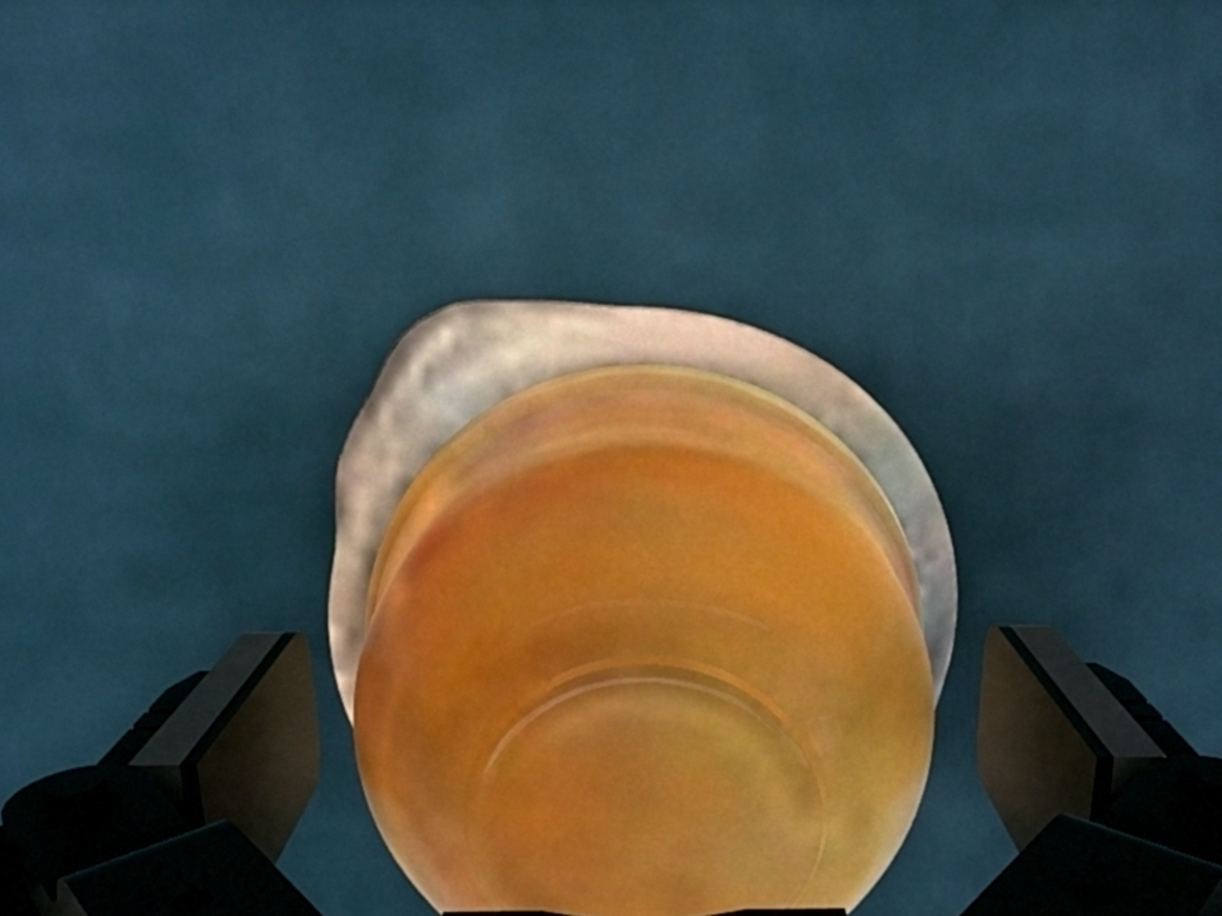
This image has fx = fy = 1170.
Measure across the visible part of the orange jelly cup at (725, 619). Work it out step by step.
Actual size ~ 8.9 cm
Edges: (330, 597), (954, 633)
Size in pixels = sqrt((954 - 330)**2 + (633 - 597)**2) = 625 px
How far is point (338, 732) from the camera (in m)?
0.174
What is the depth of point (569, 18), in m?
0.144
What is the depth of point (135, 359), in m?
0.157
